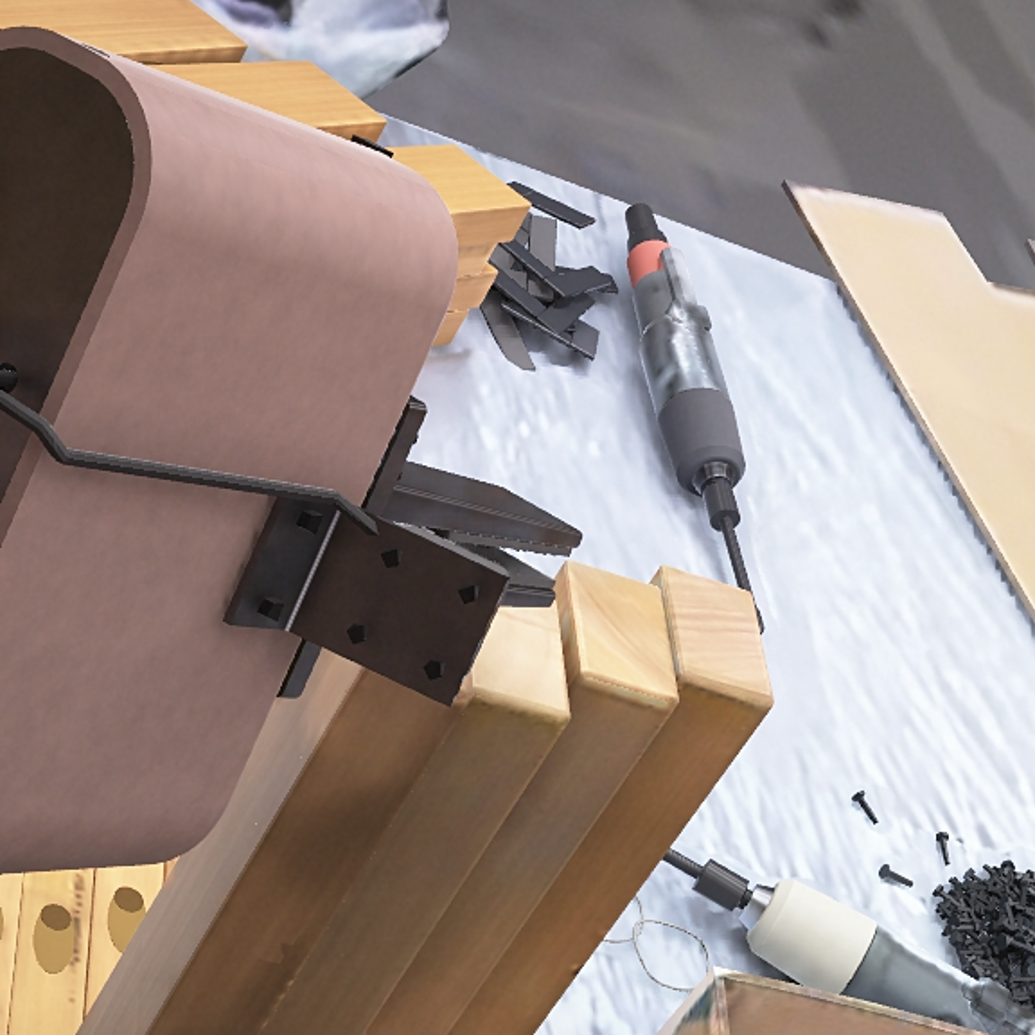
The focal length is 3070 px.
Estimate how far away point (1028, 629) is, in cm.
177.7
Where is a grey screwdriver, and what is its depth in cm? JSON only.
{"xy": [698, 380], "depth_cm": 171.4}
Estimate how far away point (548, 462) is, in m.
1.653
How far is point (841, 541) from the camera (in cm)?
174.5
